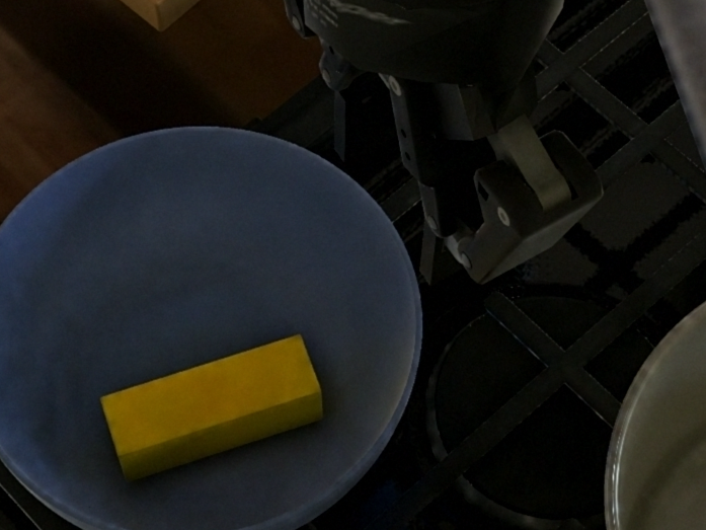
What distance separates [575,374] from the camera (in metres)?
0.753

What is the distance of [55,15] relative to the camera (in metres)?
1.984

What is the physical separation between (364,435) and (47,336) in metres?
0.134

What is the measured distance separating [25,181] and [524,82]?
1445 millimetres

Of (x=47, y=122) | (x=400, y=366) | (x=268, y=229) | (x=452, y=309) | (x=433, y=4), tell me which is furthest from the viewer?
(x=47, y=122)

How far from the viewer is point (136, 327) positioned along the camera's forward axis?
2.502 ft

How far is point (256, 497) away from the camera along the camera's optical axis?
72.6cm

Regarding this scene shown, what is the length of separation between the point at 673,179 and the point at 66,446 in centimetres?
31.3

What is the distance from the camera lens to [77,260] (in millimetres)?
753

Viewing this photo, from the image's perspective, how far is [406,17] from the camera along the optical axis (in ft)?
1.516

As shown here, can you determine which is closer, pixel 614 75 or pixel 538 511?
pixel 538 511

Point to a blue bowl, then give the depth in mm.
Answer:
[106, 239], 758 mm

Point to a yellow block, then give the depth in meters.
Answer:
(191, 403), 0.717 meters

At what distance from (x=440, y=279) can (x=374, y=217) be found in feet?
0.419

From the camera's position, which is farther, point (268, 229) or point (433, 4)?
point (268, 229)

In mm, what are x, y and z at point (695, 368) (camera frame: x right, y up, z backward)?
(124, -38, -683)

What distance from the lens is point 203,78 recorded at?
6.382ft

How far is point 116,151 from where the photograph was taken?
0.730 m

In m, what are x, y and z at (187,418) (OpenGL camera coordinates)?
(-0.063, -0.058, -0.714)
